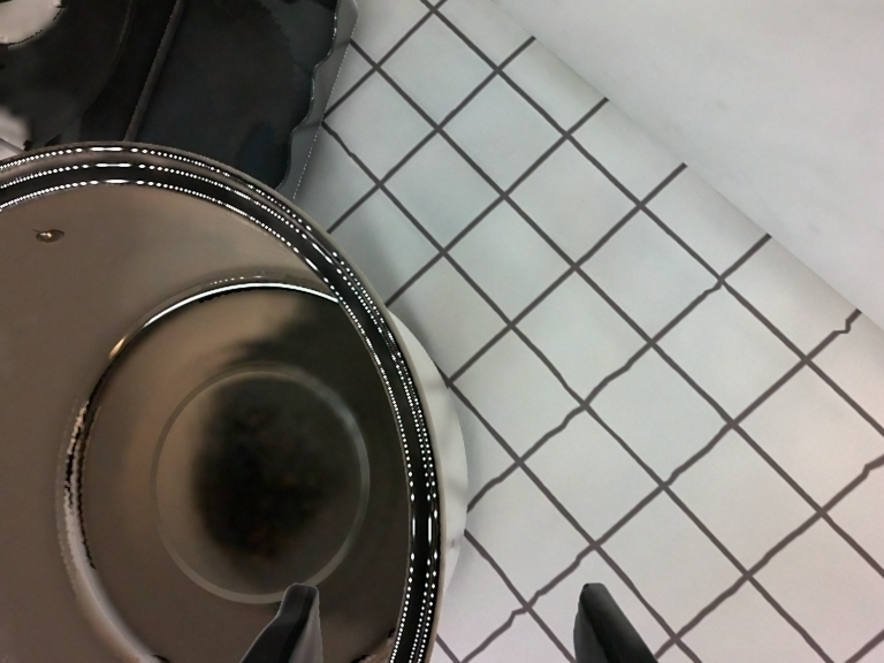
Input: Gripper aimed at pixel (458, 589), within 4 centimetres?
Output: no
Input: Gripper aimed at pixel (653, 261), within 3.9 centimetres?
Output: no
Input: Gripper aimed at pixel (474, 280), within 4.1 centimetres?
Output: yes
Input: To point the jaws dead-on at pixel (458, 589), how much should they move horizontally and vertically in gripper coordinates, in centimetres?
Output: You'd move 0.6 centimetres to the right and 10.5 centimetres down.
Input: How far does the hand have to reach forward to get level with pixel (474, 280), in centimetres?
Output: Roughly 18.6 centimetres.
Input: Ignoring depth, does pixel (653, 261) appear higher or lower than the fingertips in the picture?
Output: In the picture, pixel (653, 261) appears higher than the fingertips.
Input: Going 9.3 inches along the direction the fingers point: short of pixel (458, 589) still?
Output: no
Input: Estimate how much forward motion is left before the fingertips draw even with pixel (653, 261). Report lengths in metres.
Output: Pixel (653, 261) is 0.175 metres ahead.
